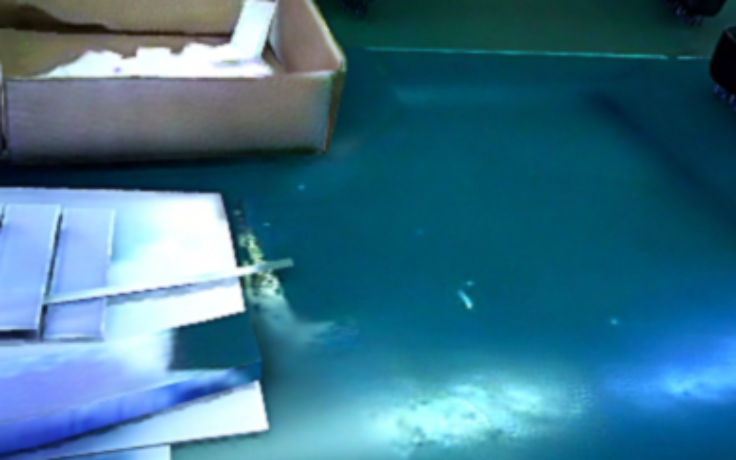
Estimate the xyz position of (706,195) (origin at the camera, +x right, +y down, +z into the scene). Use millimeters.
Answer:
(225, -22, 502)

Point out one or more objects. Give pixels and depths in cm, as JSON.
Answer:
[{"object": "pale rectangular strip", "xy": [21, 300], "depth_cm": 32.3}, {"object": "leaning white strip", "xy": [262, 14], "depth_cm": 50.8}]

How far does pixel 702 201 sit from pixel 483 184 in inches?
6.10

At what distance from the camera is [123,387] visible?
0.993 feet

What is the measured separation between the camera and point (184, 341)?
330mm

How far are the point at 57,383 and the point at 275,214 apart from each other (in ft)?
0.450

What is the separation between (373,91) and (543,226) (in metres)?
0.149

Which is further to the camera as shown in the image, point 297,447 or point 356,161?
point 356,161

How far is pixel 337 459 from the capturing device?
31.0 cm

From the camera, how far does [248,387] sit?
1.058 feet

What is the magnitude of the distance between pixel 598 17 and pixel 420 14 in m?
0.188

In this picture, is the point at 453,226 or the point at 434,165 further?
the point at 434,165

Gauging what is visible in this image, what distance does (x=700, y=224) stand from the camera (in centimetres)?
47.7

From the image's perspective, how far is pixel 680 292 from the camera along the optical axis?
0.424m

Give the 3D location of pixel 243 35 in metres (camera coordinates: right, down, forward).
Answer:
(-0.080, -0.126, 0.502)

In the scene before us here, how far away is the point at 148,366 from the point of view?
1.035 feet

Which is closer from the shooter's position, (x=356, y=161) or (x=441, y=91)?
(x=356, y=161)

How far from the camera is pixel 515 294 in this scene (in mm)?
397
